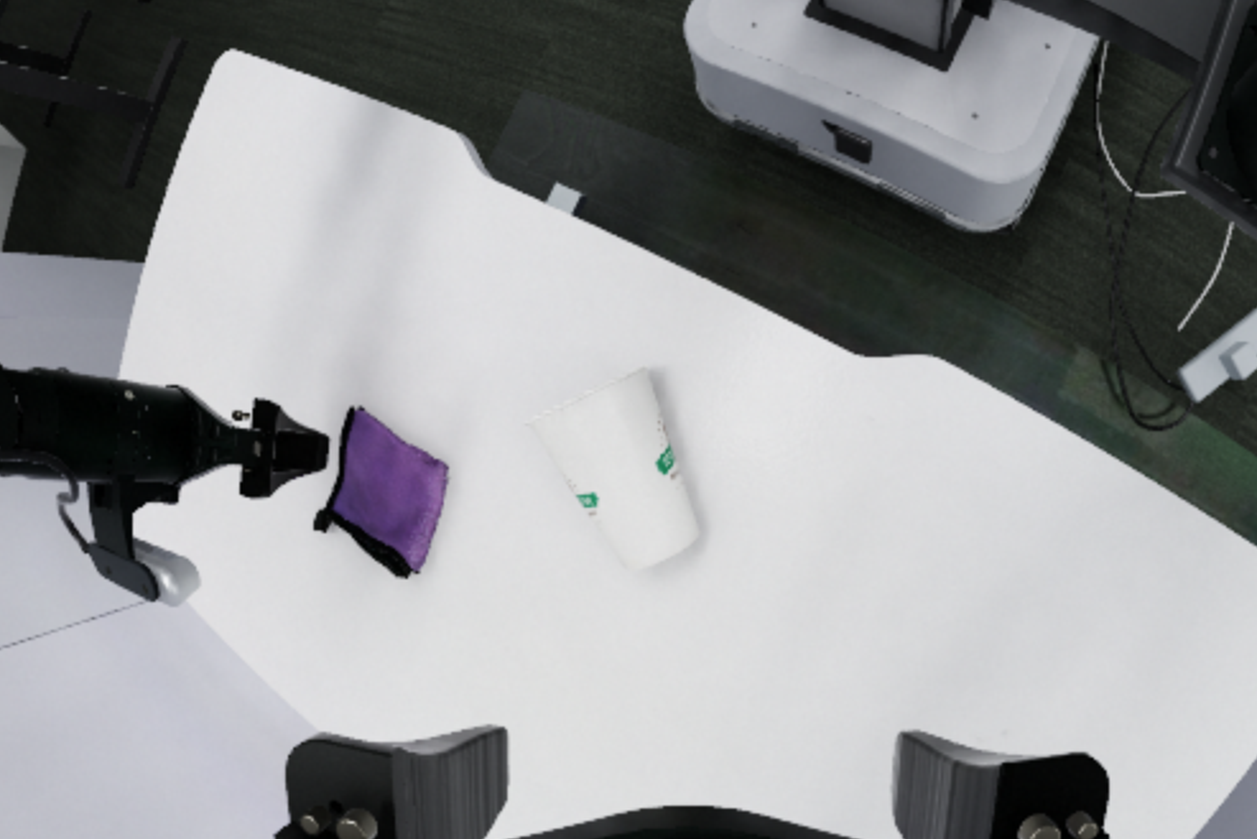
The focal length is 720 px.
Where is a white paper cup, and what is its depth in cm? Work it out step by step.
Pixel: (613, 445)
Endpoints: (585, 392), (665, 560)
Size in pixels = sqrt((665 - 585)^2 + (560 - 392)^2) = 186 px
Physical size: about 11.7 cm
Distance from the camera = focal length * physical size / size in pixels = 720 * 11.7 / 186 = 45.3 cm
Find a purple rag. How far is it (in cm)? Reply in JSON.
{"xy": [386, 496], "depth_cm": 54.0}
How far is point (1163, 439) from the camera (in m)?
1.07
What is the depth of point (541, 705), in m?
0.54
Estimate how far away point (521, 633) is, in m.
0.54
